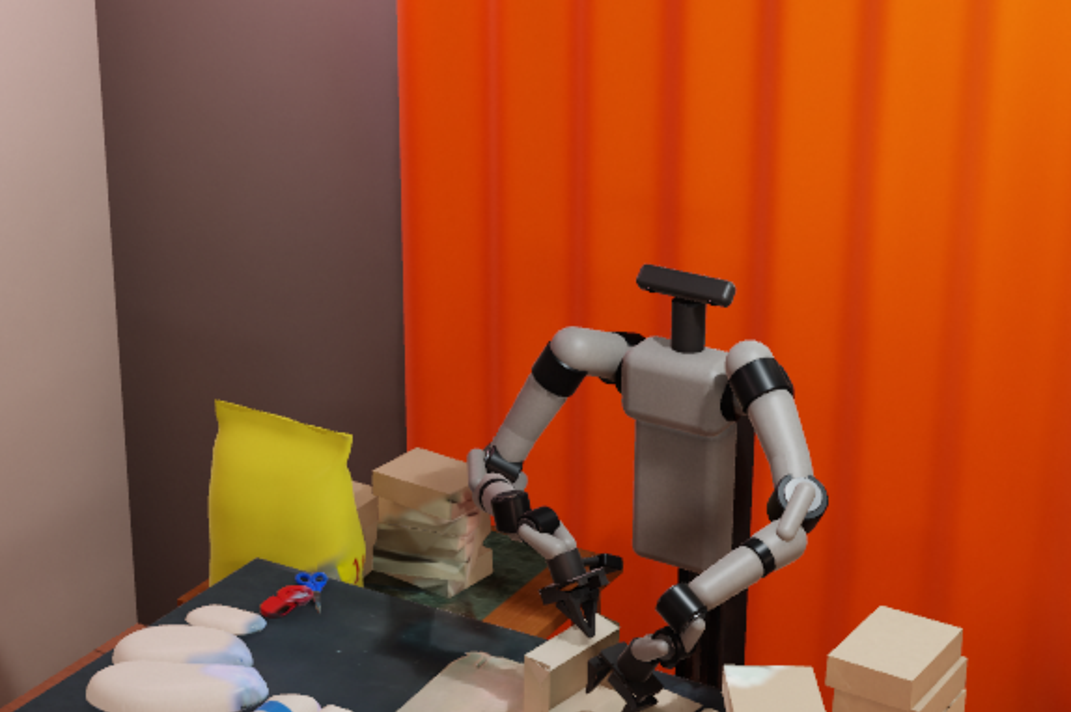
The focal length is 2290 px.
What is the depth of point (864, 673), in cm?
343.9
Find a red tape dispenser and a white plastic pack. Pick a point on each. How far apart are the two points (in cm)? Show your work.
Red tape dispenser: at (277, 606), depth ≈ 413.2 cm
White plastic pack: at (213, 688), depth ≈ 379.6 cm
Difference across the image ≈ 12.3 cm
Depth difference = 413.2 - 379.6 = 33.6 cm
Distance = √(difference across the image² + depth difference²) = √(12.3² + 33.6²) = 35.8 cm
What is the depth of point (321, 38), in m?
4.911
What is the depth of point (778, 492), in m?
3.685
